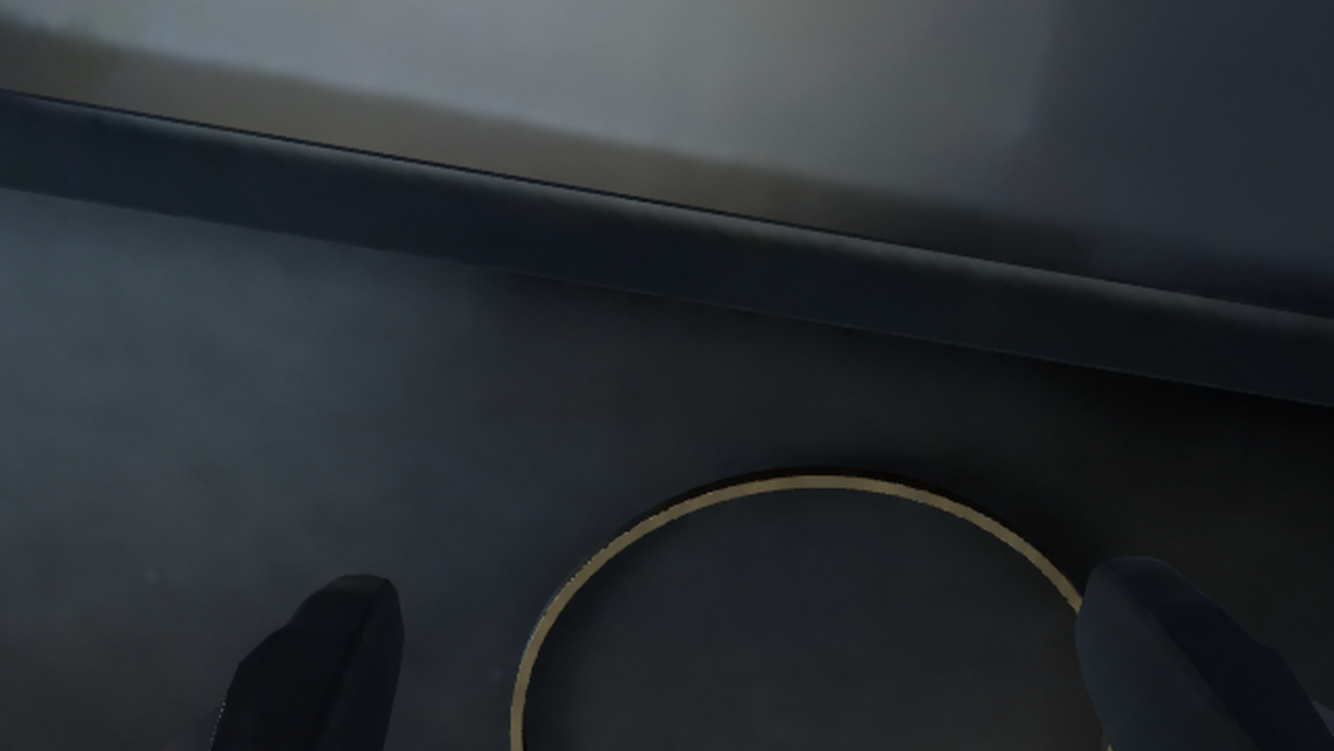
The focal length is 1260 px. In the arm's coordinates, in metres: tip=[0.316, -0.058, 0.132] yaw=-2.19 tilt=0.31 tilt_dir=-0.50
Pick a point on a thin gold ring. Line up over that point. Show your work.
Thin gold ring: pixel (861, 482)
Spot straight below the gripper: (734, 339)
Gap right in the picture: about 0.017 m
Gap up in the picture: about -0.019 m
Picture right, in the arm's axes = (cos(yaw), sin(yaw)) = (cos(-2.19), sin(-2.19)) = (-0.580, -0.814)
Picture up, in the arm's axes = (-sin(yaw), cos(yaw)) = (0.814, -0.580)
Move = gap right * picture right + gap up * picture up = 0.017 * (-0.580, -0.814) + (-0.019) * (0.814, -0.580) = (-0.025, -0.003) m
Target = tip + move = (0.316, -0.058) + (-0.025, -0.003) = (0.291, -0.061) m
Length of the move = sqrt((-0.025)^2 + (-0.003)^2) = 0.025 m
Lined up before the move (within 0.02 m)? 0.025 >= 0.02, so no
